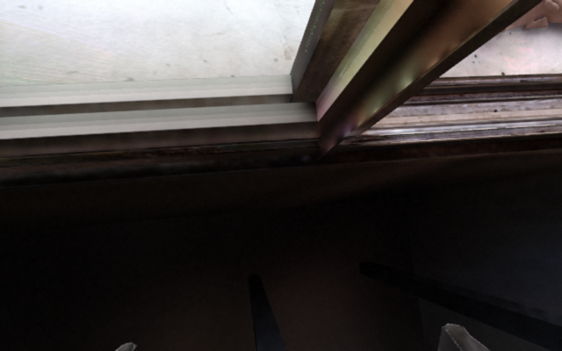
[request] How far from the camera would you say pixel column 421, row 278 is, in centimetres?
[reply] approx. 97.1 cm
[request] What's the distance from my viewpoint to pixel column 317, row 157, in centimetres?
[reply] approx. 35.0 cm
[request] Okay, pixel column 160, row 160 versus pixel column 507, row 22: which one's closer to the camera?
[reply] pixel column 507, row 22
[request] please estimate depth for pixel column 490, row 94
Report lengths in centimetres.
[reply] approx. 39.7 cm
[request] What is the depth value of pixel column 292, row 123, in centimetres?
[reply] approx. 28.4 cm
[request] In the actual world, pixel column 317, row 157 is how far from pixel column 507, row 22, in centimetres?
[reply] approx. 21.3 cm
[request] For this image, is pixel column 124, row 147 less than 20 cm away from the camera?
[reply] no
